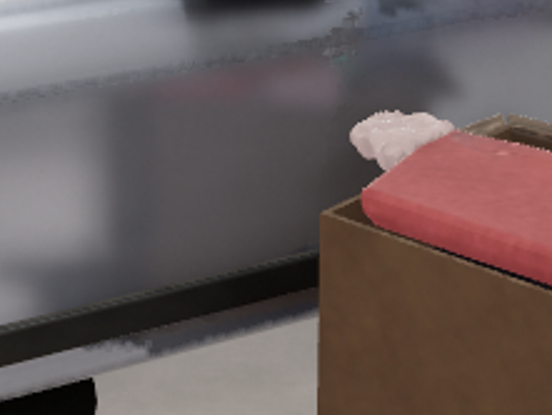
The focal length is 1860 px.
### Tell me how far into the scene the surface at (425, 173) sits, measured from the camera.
4.2ft

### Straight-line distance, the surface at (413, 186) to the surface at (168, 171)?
0.6ft

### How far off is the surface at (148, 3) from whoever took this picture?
4.4ft

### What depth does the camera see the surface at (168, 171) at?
4.5ft

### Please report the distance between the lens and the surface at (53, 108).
4.3ft

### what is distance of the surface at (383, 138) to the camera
4.4ft

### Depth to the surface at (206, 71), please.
4.4ft

